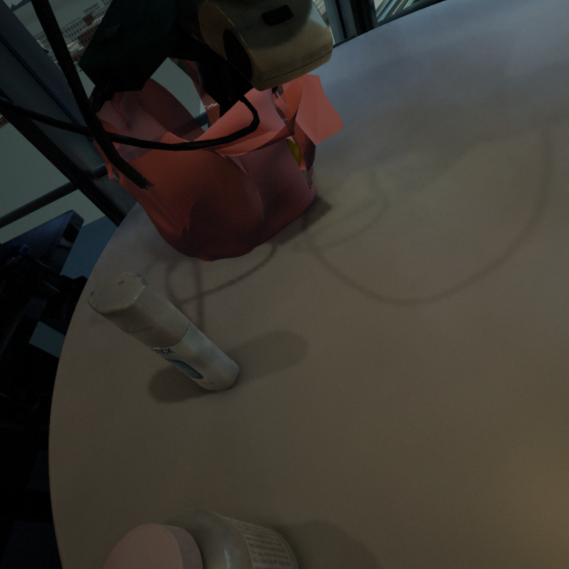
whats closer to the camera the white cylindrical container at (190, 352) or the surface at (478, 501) surface at (478, 501)
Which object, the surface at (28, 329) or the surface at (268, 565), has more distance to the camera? surface at (28, 329)
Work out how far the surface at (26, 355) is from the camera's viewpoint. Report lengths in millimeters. 574
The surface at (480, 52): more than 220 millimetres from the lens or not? Yes.
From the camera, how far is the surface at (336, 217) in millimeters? 355
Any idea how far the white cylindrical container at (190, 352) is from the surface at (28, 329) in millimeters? 415
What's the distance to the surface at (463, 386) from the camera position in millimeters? 213
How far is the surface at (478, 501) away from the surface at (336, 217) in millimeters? 256
